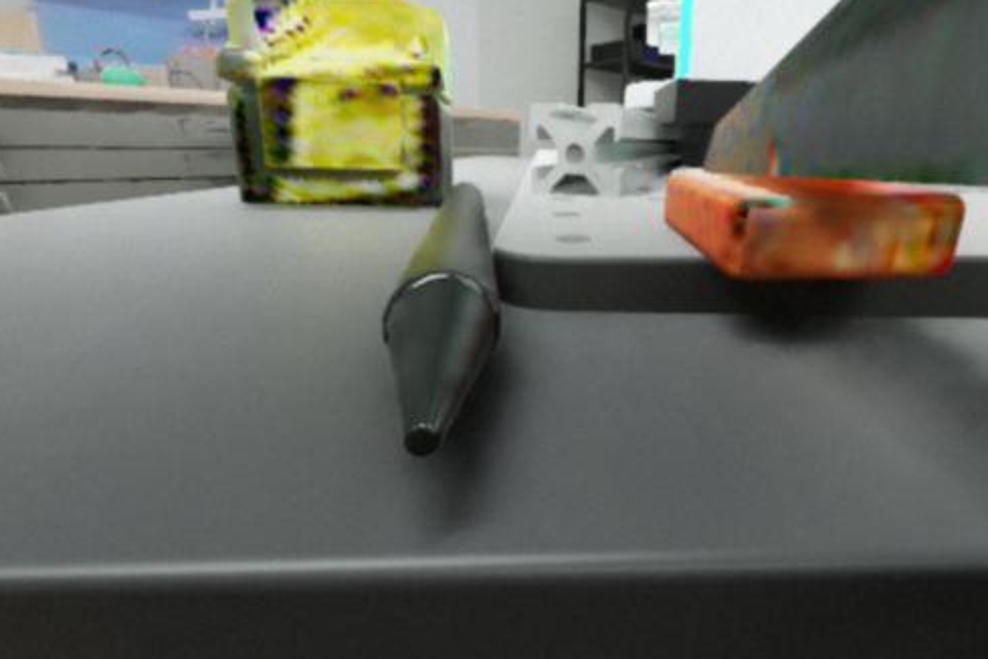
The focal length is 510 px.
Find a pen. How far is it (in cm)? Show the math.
Position in the image: (453, 273)
Opposite edges: (392, 291), (494, 348)
Apparent size = sqrt((494 - 392)^2 + (348 - 291)^2) = 117 px
Real size ≈ 1.1 cm
Distance = focal length * real size / apparent size = 510 * 1.1 / 117 = 4.8 cm
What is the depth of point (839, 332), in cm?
6.8
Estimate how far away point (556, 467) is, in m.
0.037
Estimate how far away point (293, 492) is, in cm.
3.4
